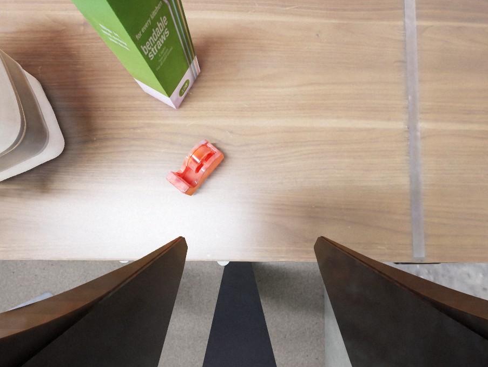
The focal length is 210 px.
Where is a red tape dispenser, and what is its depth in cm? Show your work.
Position in the image: (203, 150)
Edges: (176, 188), (213, 145)
Span in the image = sqrt((213 - 176)^2 + (188 - 145)^2) = 57 px
Physical span ≈ 8.2 cm
Depth = focal length * physical span / span in the image = 210 * 8.2 / 57 = 30.2 cm
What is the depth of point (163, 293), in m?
0.088
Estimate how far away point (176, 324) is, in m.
1.162
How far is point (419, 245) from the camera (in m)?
0.332
